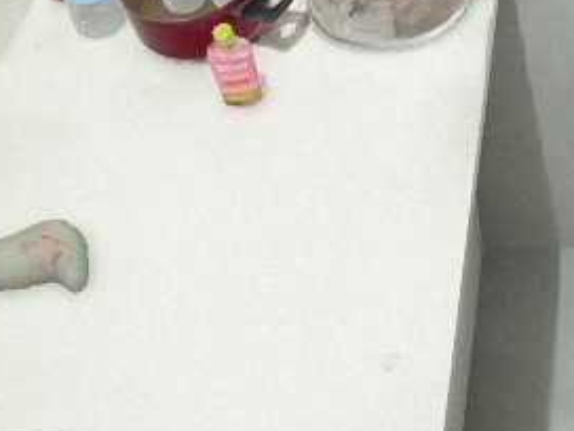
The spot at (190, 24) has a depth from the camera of 5 ft.
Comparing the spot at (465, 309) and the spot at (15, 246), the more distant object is the spot at (465, 309).
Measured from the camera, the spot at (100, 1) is 5 ft away.
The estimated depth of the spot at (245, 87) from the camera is 5 ft.
